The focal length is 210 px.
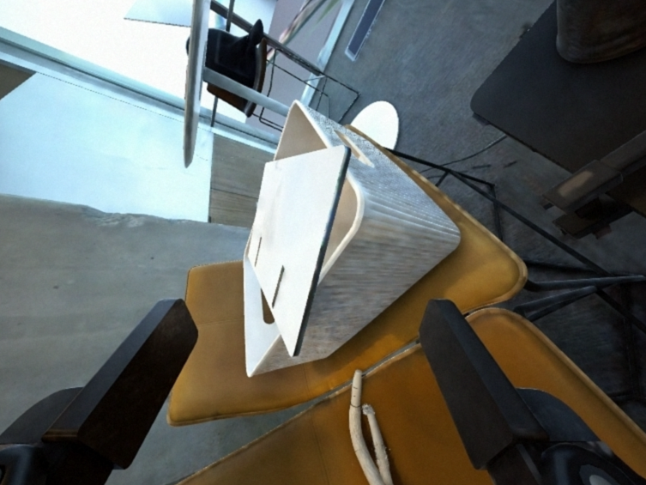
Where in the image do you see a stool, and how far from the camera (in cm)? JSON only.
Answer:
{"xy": [263, 55], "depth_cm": 130.1}

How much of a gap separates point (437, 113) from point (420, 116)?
0.097m

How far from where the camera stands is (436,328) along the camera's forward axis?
0.225 feet

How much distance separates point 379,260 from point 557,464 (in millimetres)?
167

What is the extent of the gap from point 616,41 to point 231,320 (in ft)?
2.092

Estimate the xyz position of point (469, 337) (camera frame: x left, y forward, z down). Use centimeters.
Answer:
(-4.0, 5.8, 2.6)

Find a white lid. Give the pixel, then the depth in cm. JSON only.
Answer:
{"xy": [298, 202], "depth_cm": 23.4}

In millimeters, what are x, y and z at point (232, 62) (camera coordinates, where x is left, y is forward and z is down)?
(602, 1379, -1188)

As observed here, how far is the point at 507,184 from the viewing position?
0.807 metres

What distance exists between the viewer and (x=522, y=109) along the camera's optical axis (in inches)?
8.12

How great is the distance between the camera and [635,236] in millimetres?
569

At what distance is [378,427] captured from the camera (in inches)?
12.44

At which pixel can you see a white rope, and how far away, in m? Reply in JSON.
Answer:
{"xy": [383, 460], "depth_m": 0.295}

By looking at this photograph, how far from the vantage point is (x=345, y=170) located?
16.9 cm

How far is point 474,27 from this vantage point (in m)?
0.968

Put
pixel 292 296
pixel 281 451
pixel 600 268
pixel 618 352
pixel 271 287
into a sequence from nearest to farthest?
pixel 292 296 → pixel 271 287 → pixel 281 451 → pixel 600 268 → pixel 618 352

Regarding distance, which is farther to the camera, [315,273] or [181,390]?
[181,390]

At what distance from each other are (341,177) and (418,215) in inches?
3.29

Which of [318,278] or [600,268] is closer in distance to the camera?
[318,278]

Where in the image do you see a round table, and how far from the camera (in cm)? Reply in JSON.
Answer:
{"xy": [200, 13], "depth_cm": 63.2}

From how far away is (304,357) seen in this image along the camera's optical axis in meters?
0.368
